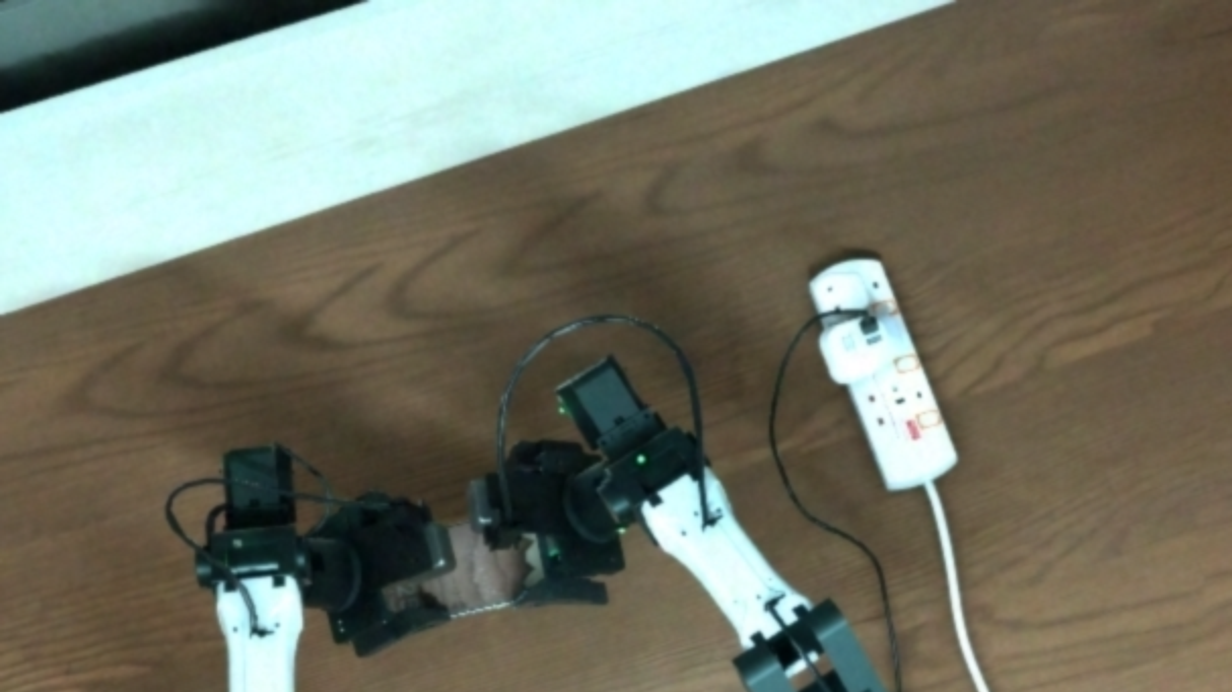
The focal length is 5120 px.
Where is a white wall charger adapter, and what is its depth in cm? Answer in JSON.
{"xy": [857, 358], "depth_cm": 440.7}
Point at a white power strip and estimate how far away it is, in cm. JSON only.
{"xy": [896, 431], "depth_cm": 442.2}
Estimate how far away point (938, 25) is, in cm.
455.4
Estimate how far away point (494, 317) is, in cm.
449.1
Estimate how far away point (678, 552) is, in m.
4.015
